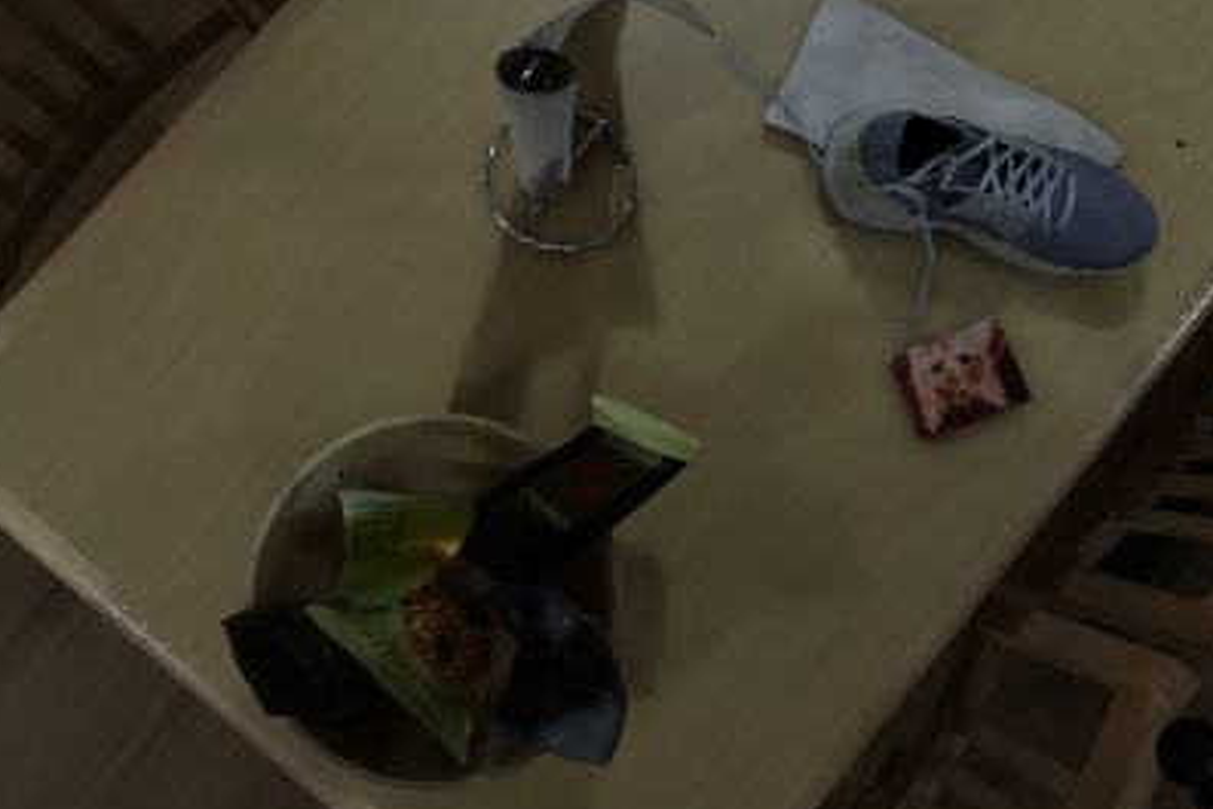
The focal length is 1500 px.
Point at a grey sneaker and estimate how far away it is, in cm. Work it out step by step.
Location: (1098, 219)
Edge pixels: (824, 150), (1157, 239)
Size in the image = √((1157 − 824)² + (239 − 150)²) = 345 px
Physical size ≈ 27.0 cm
Distance = focal length × physical size / size in the image = 1500 × 27.0 / 345 = 117.4 cm
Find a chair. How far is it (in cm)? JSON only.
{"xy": [1092, 807], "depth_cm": 111.7}
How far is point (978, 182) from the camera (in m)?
1.17
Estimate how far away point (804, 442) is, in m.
1.22
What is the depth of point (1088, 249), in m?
1.18
